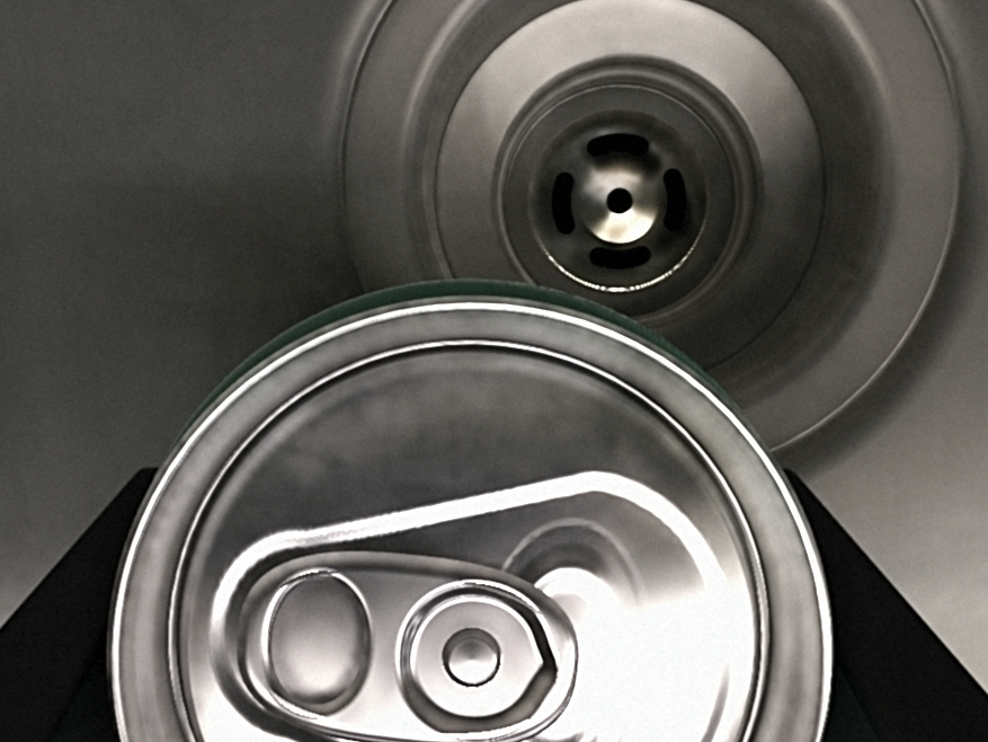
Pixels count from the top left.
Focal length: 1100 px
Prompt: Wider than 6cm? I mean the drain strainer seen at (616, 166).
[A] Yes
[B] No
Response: [B] No

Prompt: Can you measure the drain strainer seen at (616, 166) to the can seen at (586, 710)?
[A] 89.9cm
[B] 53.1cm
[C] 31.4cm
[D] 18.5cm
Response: [D] 18.5cm

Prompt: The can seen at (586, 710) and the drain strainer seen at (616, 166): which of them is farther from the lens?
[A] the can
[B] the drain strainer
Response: [B] the drain strainer

